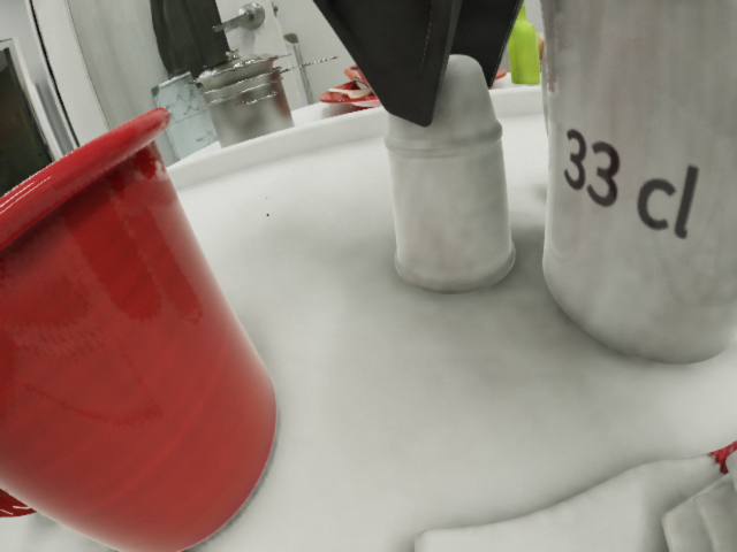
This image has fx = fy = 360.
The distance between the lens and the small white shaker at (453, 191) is 3.9 in.
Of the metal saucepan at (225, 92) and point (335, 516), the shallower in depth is point (335, 516).
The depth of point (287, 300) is 5.2 in.
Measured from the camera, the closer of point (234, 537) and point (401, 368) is point (234, 537).
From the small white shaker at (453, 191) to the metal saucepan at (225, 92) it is 12.6 in.
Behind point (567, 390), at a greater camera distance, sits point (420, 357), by 0.8 in.
